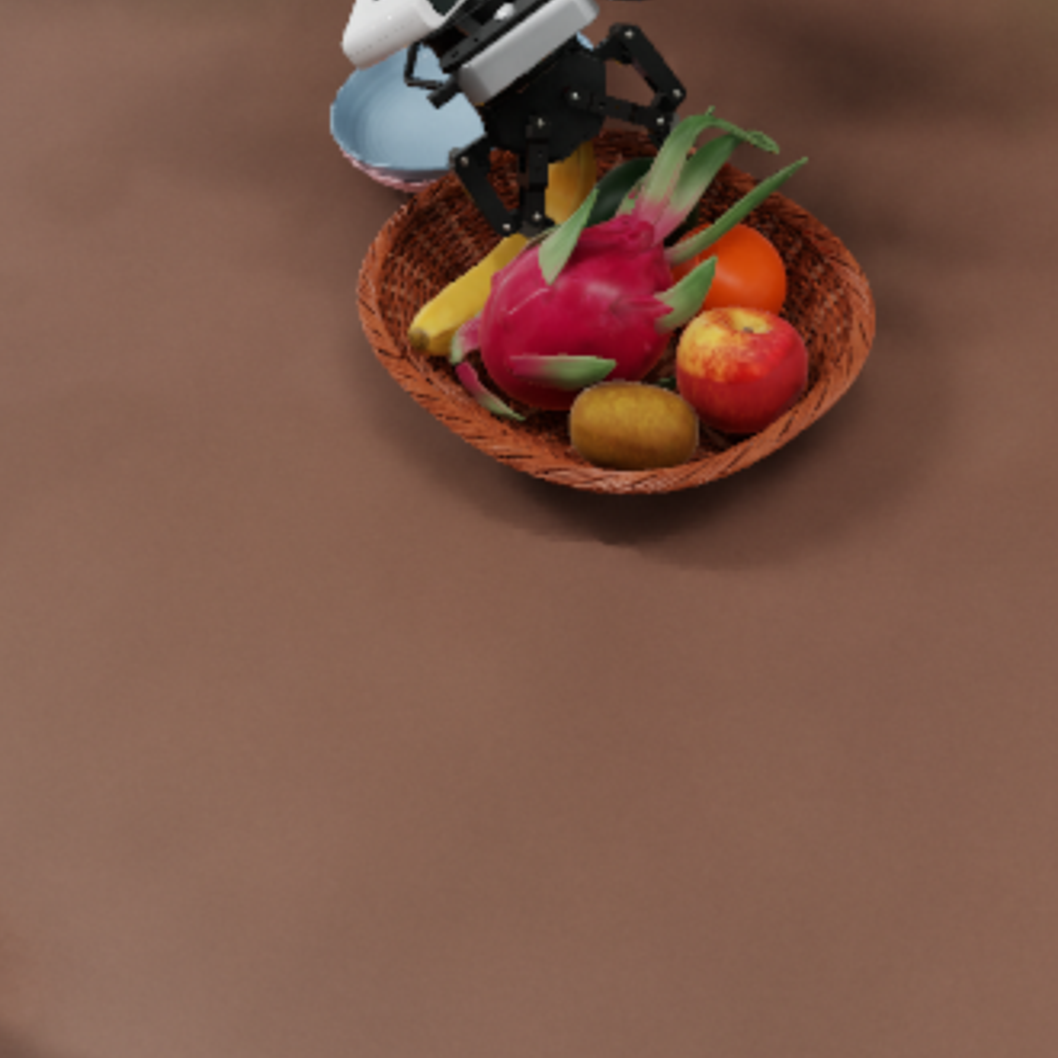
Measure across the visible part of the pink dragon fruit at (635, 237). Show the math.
Physical size ≈ 19.5 cm
Edges: (539, 407), (708, 109)
Size in the image = sqrt((708 - 539)^2 + (407 - 109)^2) = 343 px
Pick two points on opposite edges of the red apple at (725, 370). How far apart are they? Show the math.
Physical size ≈ 7.2 cm
Edges: (677, 370), (807, 370)
Size in the image = 807 - 677 = 130 px
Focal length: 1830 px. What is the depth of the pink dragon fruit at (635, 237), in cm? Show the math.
Distance = focal length * physical size / size in the image = 1830 * 19.5 / 343 = 104.0 cm
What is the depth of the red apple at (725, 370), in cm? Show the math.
Distance = focal length * physical size / size in the image = 1830 * 7.2 / 130 = 101.4 cm
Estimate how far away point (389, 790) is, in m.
0.933
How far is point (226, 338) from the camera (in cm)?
123.2
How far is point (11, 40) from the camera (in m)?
1.601
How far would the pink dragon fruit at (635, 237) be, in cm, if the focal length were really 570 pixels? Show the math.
Distance = focal length * physical size / size in the image = 570 * 19.5 / 343 = 32.4 cm
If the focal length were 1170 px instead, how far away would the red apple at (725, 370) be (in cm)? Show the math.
Distance = focal length * physical size / size in the image = 1170 * 7.2 / 130 = 64.8 cm
